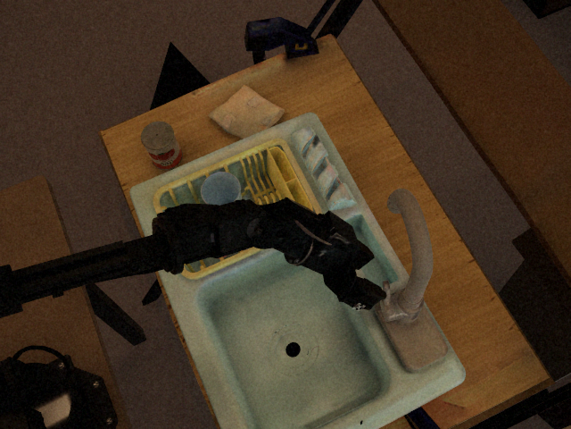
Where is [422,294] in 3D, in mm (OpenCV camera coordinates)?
(136, 79, 628)

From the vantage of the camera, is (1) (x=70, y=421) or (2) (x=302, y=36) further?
(2) (x=302, y=36)

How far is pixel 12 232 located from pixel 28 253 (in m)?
0.044

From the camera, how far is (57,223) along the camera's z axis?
91.0 cm

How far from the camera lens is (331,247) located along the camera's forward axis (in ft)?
1.932

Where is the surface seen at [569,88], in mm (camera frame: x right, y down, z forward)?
(373, -166, 829)

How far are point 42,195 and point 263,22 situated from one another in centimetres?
41.3

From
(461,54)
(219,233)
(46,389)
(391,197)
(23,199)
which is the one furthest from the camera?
(23,199)

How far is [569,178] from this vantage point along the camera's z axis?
2.543 feet

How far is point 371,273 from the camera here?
77.5 centimetres

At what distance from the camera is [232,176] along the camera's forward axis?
30.60 inches

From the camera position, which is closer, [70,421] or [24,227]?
[70,421]

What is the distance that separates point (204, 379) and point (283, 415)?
106 millimetres

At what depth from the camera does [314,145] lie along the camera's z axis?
2.604 feet

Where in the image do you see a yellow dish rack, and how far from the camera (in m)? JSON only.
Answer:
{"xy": [281, 164], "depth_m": 0.825}

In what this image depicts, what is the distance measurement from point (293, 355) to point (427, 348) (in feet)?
0.578

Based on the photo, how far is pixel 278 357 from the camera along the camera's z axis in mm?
763

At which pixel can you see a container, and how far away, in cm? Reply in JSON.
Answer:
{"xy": [168, 158], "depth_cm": 88.3}

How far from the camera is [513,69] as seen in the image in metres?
0.847

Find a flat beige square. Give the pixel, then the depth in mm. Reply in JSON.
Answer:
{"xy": [249, 106], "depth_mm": 924}
